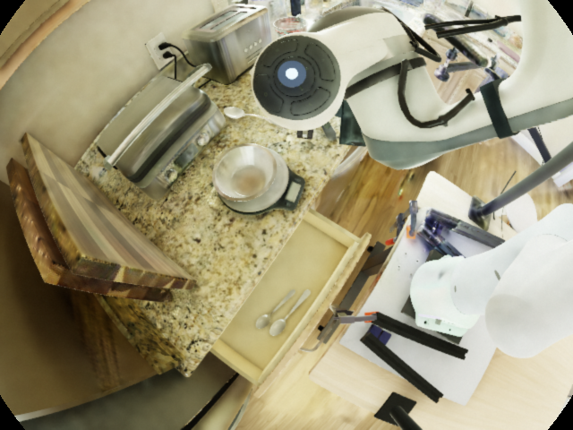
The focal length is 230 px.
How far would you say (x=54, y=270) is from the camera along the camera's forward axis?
0.575 ft

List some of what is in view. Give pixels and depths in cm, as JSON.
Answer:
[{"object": "bowl", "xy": [245, 178], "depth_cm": 51.0}, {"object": "cabinet drawer", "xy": [304, 263], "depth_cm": 62.5}, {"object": "wooden cutting board", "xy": [68, 215], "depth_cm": 22.0}, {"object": "panini grill", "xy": [163, 130], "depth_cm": 46.0}, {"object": "small silver utensil", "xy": [265, 320], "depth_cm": 57.7}]

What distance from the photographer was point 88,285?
236mm

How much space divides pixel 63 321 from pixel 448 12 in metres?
2.395

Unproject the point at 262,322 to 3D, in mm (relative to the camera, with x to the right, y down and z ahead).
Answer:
(-63, 288, 575)

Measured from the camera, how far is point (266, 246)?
488 mm

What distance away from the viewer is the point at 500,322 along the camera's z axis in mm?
146

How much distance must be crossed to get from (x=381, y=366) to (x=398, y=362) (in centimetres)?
4.5

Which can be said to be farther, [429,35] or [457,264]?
[429,35]

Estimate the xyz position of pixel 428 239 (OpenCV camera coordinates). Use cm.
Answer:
(36.8, 6.4, 52.5)

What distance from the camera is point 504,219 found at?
1334 mm

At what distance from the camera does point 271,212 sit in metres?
0.512

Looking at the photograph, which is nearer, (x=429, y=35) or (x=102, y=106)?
(x=102, y=106)

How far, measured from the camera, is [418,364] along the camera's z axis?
438mm

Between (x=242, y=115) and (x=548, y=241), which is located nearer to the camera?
(x=548, y=241)

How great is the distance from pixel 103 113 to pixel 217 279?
0.605 meters

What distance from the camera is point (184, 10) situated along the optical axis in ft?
1.644

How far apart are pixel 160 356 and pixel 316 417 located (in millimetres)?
1249
